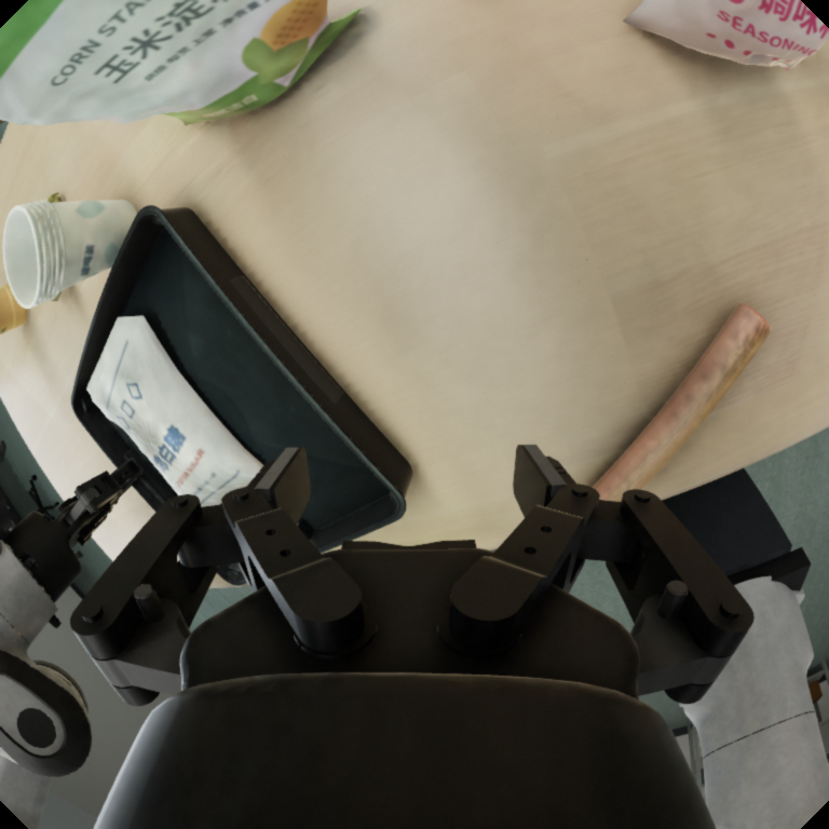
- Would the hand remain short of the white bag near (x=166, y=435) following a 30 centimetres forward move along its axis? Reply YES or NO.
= NO
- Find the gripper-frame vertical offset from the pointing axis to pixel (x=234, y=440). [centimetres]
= 4 down
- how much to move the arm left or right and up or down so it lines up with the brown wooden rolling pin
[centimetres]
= 16 to the right, 1 up
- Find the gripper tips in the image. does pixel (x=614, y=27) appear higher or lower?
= higher
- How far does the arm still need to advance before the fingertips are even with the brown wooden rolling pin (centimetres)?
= 4
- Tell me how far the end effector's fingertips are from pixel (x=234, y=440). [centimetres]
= 20
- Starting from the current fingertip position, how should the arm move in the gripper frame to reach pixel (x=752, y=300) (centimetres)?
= 20 to the right, 8 up, 4 forward
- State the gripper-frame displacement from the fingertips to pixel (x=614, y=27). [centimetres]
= 11 to the right, 23 up, 3 forward
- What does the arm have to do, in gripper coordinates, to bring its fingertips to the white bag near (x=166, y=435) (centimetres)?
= 21 to the left, 4 down, 12 forward
